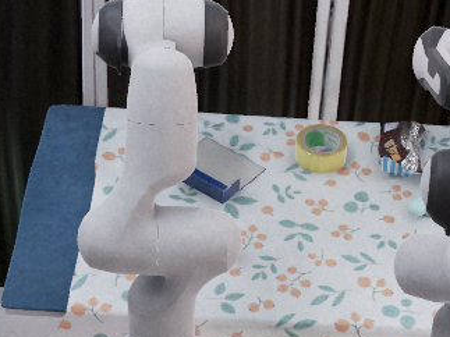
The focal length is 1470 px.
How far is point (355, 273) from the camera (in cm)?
276.9
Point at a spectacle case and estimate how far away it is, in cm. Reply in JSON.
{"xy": [219, 169], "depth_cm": 297.4}
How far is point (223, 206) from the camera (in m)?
2.895
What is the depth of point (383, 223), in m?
2.872
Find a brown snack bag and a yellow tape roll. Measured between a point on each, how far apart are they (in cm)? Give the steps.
Brown snack bag: pixel (397, 145), depth: about 297.8 cm
Yellow tape roll: pixel (332, 165), depth: about 296.5 cm
Offset across the image: about 14.0 cm
Depth offset = 297.8 - 296.5 = 1.3 cm
Straight-line distance = sqrt(offset across the image^2 + depth offset^2) = sqrt(14.0^2 + 1.3^2) = 14.1 cm
